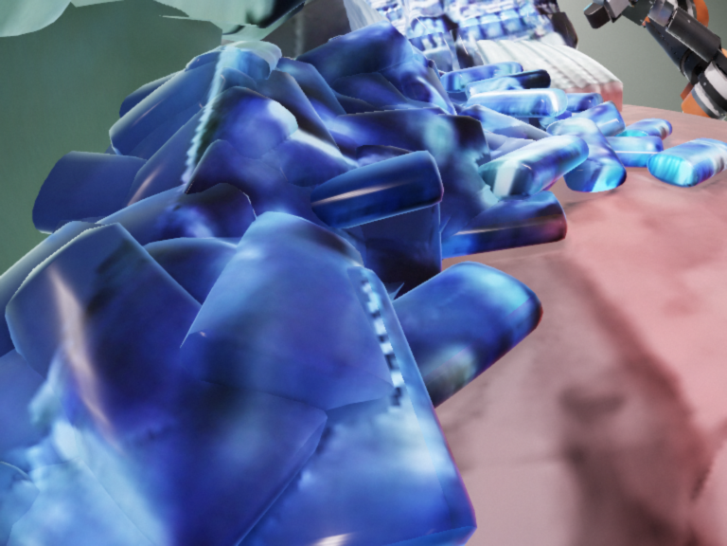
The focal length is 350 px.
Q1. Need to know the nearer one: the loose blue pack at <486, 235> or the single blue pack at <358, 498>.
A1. the single blue pack

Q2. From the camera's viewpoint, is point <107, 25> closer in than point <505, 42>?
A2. yes

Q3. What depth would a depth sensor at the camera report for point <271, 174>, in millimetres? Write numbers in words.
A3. one hundred three millimetres

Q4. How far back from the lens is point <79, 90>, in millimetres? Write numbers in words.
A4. eighty-eight millimetres

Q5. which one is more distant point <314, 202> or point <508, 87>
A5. point <508, 87>

